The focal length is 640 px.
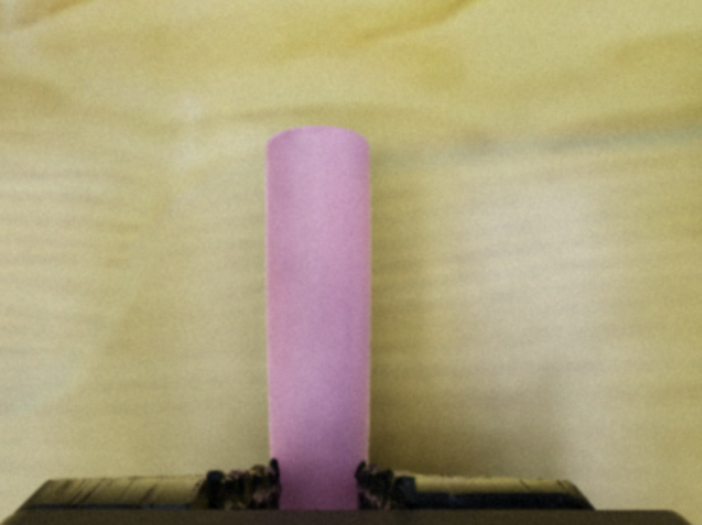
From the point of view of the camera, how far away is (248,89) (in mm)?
182

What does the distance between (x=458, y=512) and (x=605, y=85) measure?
134mm

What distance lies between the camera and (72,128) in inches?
7.46

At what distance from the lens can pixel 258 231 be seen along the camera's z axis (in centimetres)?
17.7

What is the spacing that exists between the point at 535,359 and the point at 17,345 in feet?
0.460

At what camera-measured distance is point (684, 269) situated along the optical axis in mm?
160

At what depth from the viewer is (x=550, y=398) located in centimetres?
16.2

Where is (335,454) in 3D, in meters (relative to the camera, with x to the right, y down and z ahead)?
(-0.003, 0.036, 0.132)

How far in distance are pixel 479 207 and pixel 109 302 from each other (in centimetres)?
10.5

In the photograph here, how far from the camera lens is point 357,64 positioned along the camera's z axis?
0.584ft

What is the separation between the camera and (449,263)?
0.554 feet

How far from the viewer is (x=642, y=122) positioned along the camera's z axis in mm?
165

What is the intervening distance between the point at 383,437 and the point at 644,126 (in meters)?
0.103

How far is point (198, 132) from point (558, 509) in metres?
0.143

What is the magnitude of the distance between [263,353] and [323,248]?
51mm

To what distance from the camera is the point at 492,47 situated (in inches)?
6.79

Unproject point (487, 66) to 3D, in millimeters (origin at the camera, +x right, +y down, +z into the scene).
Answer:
(38, -55, 172)

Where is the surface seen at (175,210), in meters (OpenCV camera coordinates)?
(-0.050, -0.015, 0.182)
